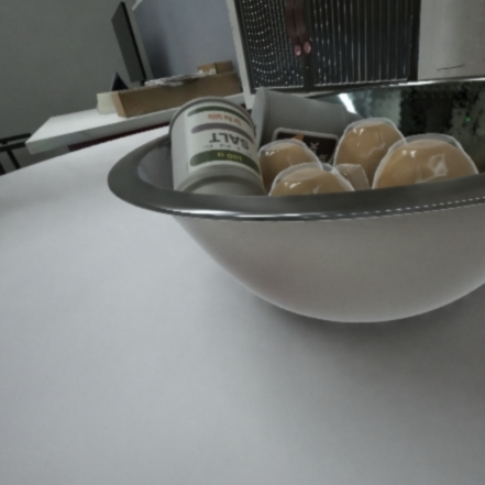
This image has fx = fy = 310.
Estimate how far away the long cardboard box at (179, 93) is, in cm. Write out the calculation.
Actual size: about 46.2 cm
Endpoints: (114, 106), (239, 83)
Size in pixels = sqrt((239 - 114)^2 + (106 - 83)^2) = 127 px
Depth = focal length * actual size / size in pixels = 310 * 46.2 / 127 = 112.8 cm
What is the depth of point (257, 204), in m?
0.06
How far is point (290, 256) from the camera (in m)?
0.08
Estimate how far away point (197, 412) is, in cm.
10.3
